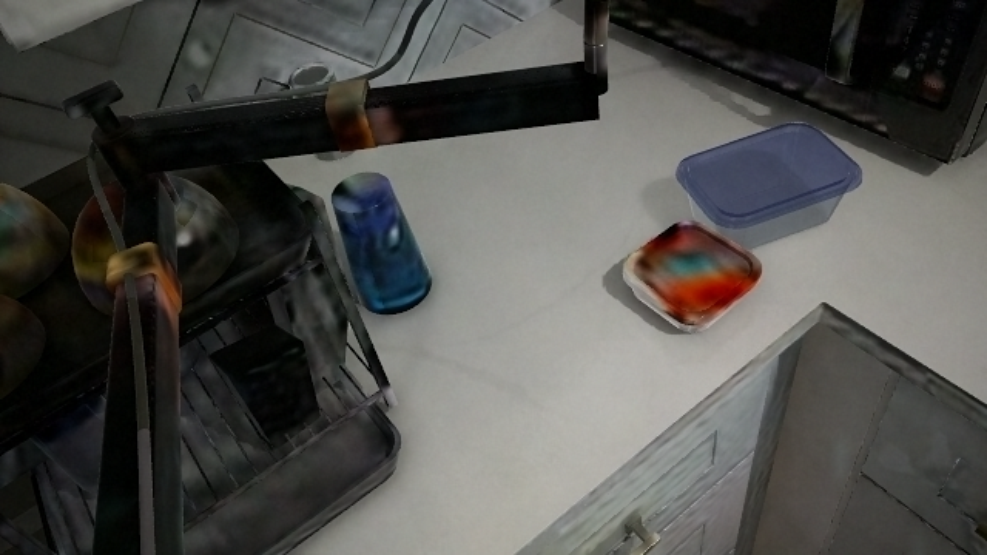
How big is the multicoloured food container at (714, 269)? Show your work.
Actual size ≈ 10.5 cm
Edges: (650, 306), (732, 240)
Size in pixels = sqrt((732 - 650)^2 + (306 - 240)^2) = 105 px
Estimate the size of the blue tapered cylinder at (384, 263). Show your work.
Actual size ≈ 15.0 cm
Edges: (348, 177), (405, 311)
Size in pixels = sqrt((405 - 348)^2 + (311 - 177)^2) = 146 px
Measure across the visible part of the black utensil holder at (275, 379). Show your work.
Actual size ≈ 6.4 cm
Edges: (239, 403), (306, 360)
Size in pixels = sqrt((306 - 239)^2 + (403 - 360)^2) = 80 px
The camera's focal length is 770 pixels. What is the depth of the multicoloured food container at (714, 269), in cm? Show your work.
Distance from the camera = focal length * actual size / size in pixels = 770 * 10.5 / 105 = 77.0 cm
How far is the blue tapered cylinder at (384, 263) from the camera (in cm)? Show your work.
Distance from the camera = focal length * actual size / size in pixels = 770 * 15.0 / 146 = 79.1 cm
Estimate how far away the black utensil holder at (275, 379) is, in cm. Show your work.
Distance from the camera = focal length * actual size / size in pixels = 770 * 6.4 / 80 = 61.6 cm
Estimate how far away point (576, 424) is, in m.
0.68
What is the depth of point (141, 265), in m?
0.33
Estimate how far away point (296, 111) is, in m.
0.38
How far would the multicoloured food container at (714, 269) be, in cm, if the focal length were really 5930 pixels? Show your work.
Distance from the camera = focal length * actual size / size in pixels = 5930 * 10.5 / 105 = 593.0 cm
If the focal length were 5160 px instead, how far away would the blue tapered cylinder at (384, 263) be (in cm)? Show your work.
Distance from the camera = focal length * actual size / size in pixels = 5160 * 15.0 / 146 = 530.1 cm
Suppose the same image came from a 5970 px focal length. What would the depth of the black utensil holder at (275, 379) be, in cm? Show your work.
Distance from the camera = focal length * actual size / size in pixels = 5970 * 6.4 / 80 = 477.6 cm
